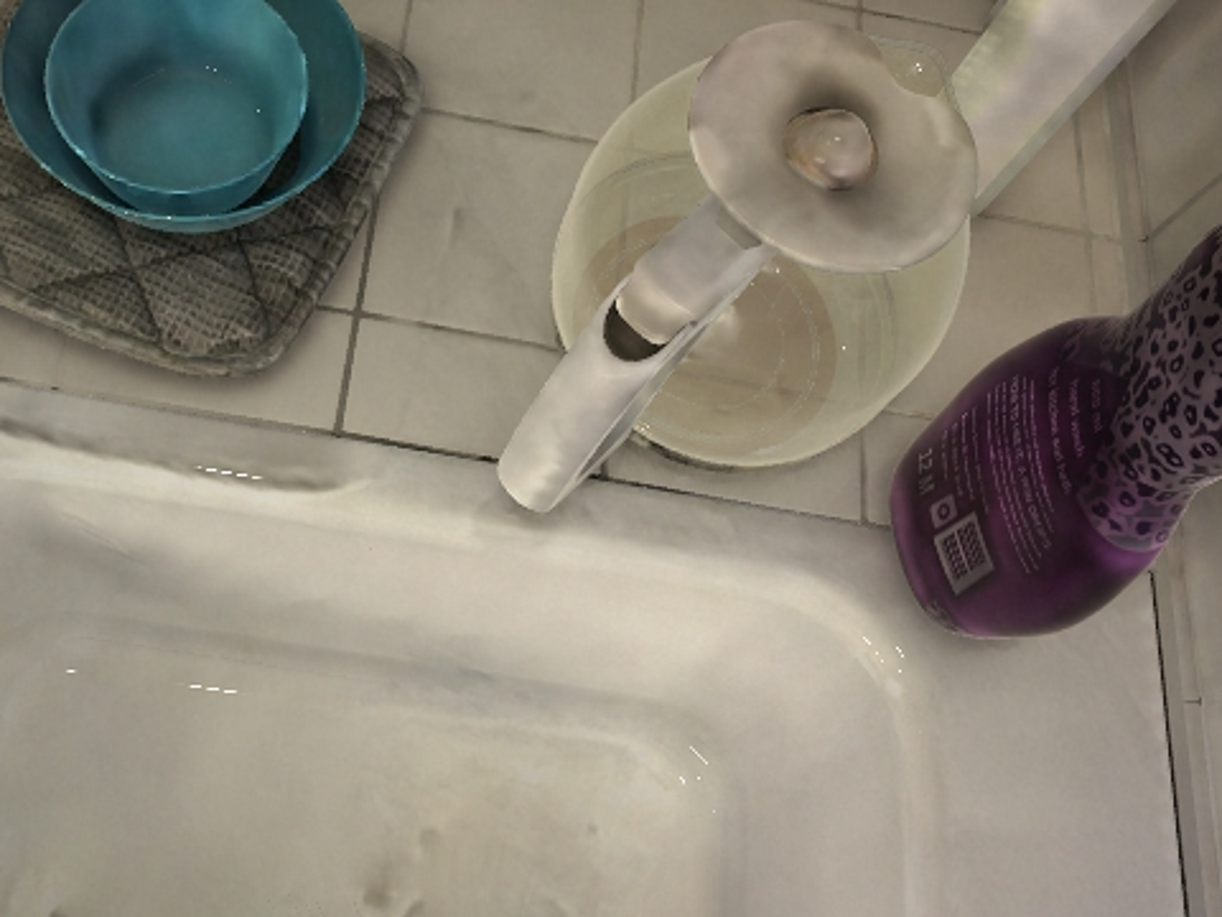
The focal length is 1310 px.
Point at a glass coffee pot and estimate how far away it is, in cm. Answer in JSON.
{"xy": [731, 301], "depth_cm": 44.1}
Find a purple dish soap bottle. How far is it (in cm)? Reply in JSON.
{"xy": [1070, 447], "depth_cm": 42.6}
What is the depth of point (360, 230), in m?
0.57
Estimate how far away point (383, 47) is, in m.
0.60
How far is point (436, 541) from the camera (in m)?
0.53
